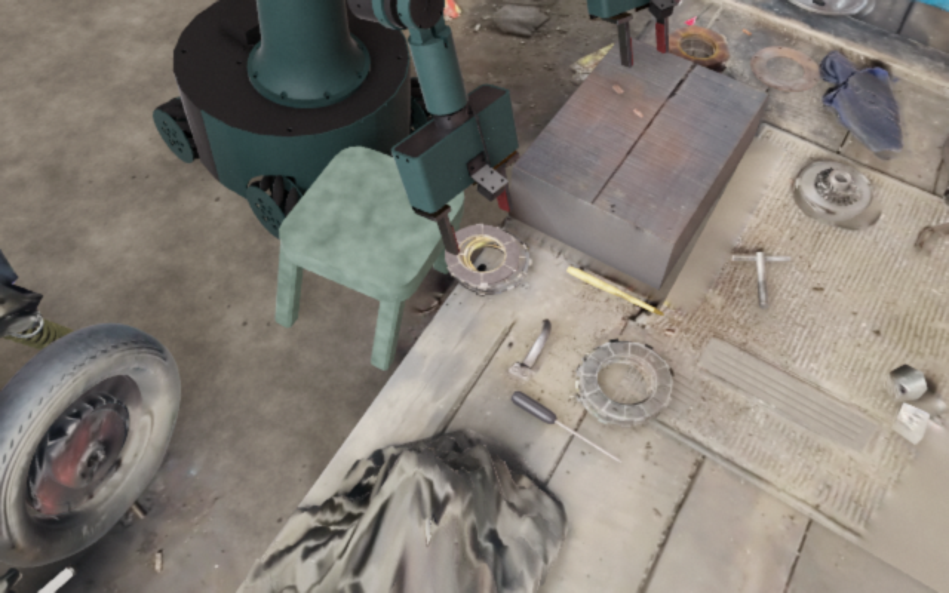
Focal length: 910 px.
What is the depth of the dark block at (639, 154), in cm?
121.5
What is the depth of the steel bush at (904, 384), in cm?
104.7
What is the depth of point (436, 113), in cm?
97.3
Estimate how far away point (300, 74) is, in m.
1.769
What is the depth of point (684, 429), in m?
1.053
